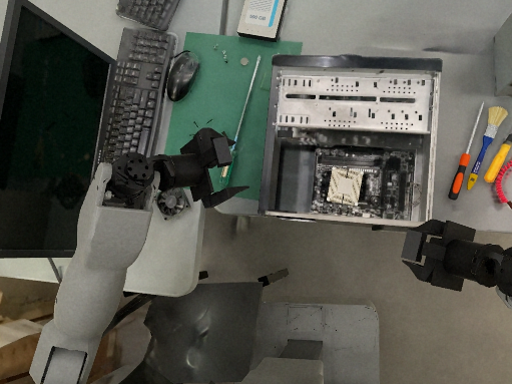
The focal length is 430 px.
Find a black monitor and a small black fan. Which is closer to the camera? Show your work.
Black monitor: pixel (50, 109), depth ≈ 87.9 cm
Small black fan: pixel (172, 203), depth ≈ 106.5 cm
Compare the depths: 87.9 < 106.5
Closer: black monitor
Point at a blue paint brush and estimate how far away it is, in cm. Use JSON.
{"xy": [490, 130], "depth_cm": 97.4}
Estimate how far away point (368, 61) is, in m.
0.86
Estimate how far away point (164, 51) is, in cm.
110.2
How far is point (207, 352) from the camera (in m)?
1.32
